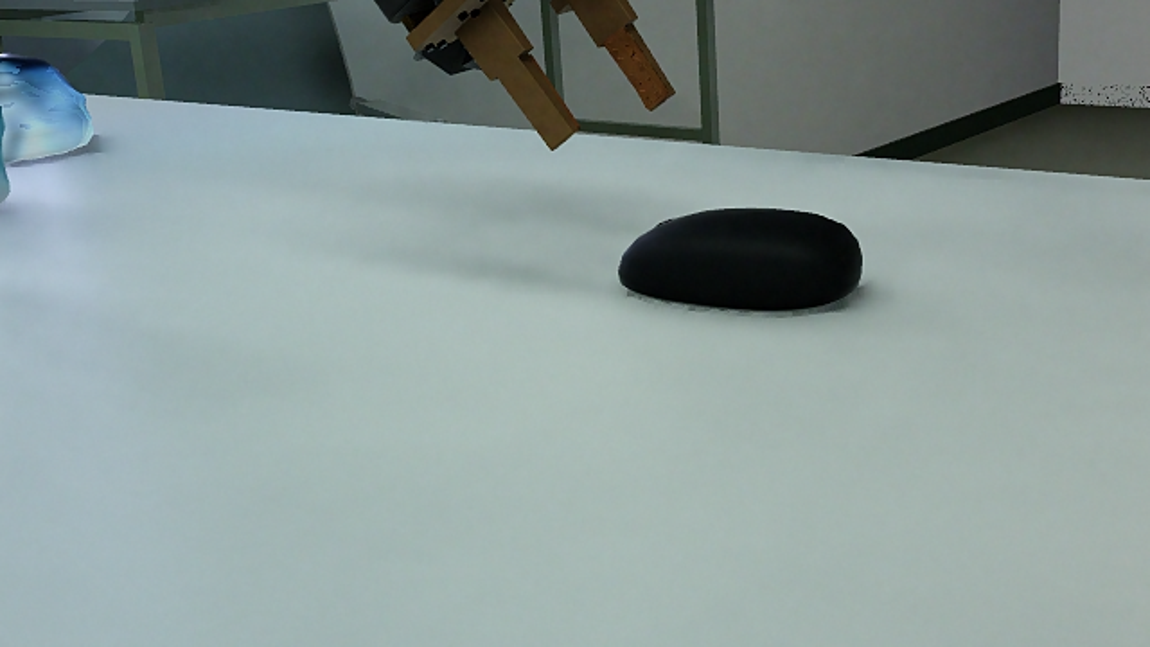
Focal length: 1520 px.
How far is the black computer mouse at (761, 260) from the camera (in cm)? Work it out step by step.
True size ≈ 9.6 cm
Opposite edges: (621, 260), (862, 260)
Apparent size = 862 - 621 = 241 px
Depth = focal length × true size / apparent size = 1520 × 9.6 / 241 = 60.5 cm
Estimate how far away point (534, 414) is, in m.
0.489
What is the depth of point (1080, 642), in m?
0.329
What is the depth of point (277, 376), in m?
0.545
